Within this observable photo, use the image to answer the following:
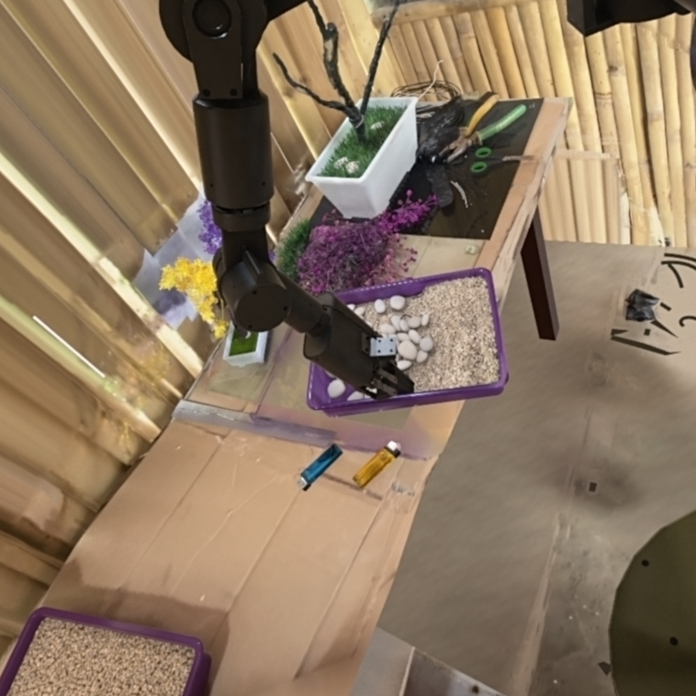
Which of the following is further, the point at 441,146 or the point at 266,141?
the point at 441,146

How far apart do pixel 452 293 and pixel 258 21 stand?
646 millimetres

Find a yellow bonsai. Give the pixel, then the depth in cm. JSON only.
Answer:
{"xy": [204, 282], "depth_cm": 98.7}

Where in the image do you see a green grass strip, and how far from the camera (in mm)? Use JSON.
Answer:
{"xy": [297, 240], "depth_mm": 1246}

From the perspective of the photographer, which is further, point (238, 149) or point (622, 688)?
point (622, 688)

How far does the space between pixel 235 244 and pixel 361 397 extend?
0.410 meters

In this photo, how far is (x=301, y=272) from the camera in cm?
115.7

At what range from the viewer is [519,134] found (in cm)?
120.2

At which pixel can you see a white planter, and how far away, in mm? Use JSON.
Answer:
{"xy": [374, 194], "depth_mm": 1157}

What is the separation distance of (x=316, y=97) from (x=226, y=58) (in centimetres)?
68.4

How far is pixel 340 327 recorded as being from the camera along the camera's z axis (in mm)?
775

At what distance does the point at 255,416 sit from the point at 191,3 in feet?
2.396

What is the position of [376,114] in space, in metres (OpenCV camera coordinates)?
(0.057, -0.472, 1.229)

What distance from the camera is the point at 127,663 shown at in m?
0.814

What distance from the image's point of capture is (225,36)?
0.394m

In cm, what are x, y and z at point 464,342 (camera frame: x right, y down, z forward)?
(17.7, -0.8, 92.6)

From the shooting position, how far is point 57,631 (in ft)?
2.893

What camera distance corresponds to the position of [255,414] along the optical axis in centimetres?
103.3

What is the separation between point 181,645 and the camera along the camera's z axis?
0.800 m

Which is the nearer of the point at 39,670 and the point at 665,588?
the point at 39,670
